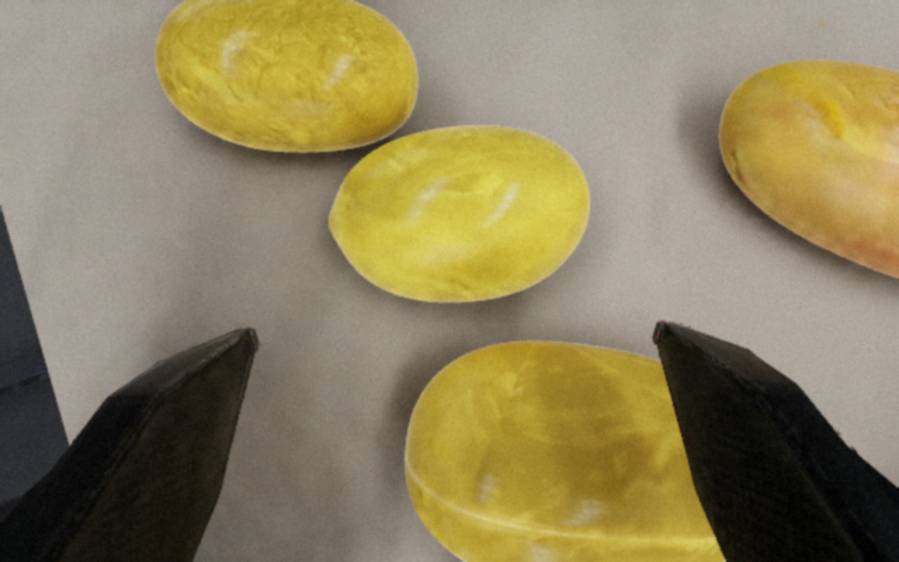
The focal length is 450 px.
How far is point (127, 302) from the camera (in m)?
0.15
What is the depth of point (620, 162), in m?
0.17
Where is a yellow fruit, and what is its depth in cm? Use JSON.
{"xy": [278, 72], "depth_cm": 12.2}
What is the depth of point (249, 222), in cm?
15.4
